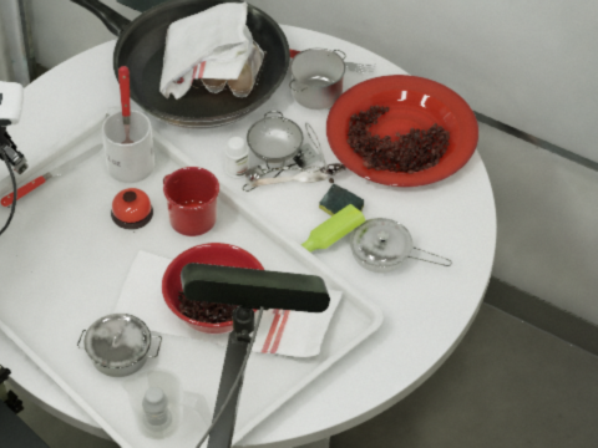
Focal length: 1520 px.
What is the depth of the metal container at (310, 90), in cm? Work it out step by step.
Real size ≈ 11.2 cm
Opposite edges: (314, 109), (319, 47)
Size in pixels = sqrt((319 - 314)^2 + (109 - 47)^2) = 62 px
Depth = focal length * real size / size in pixels = 1520 * 11.2 / 62 = 274.6 cm
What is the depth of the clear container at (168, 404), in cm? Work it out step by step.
Real size ≈ 9.9 cm
Opposite edges: (154, 368), (178, 430)
Size in pixels = sqrt((178 - 154)^2 + (430 - 368)^2) = 66 px
Depth = focal length * real size / size in pixels = 1520 * 9.9 / 66 = 228.0 cm
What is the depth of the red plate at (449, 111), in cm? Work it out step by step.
Real size ≈ 25.6 cm
Opposite edges: (326, 130), (478, 130)
Size in pixels = 478 - 326 = 152 px
Depth = focal length * real size / size in pixels = 1520 * 25.6 / 152 = 256.0 cm
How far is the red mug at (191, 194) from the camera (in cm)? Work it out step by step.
Real size ≈ 11.3 cm
Opposite edges: (191, 166), (191, 236)
Size in pixels = 236 - 166 = 70 px
Depth = focal length * real size / size in pixels = 1520 * 11.3 / 70 = 245.4 cm
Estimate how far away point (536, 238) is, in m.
3.023
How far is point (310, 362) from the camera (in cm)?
232.1
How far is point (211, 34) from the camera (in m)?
2.664
